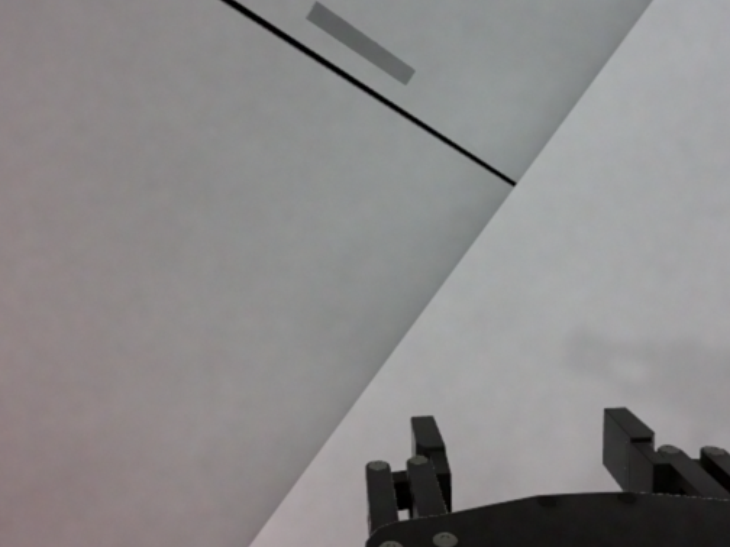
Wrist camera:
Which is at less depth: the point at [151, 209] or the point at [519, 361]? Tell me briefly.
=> The point at [151, 209] is in front.
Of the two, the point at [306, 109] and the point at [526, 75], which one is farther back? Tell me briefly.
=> The point at [526, 75], by depth.
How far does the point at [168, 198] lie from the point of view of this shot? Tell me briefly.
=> Somewhere near 27.4 cm.
